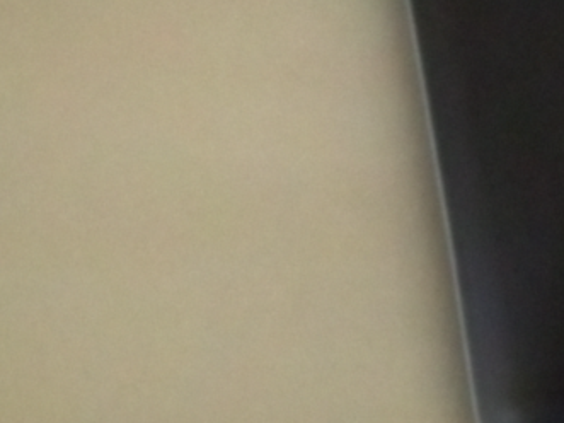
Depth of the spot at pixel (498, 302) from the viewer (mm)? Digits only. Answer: 424
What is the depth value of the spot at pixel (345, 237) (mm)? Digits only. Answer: 442
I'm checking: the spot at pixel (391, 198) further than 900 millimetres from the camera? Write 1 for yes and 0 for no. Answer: 0
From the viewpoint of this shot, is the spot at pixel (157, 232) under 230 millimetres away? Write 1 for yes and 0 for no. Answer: 0
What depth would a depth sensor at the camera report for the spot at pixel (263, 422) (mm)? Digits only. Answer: 434
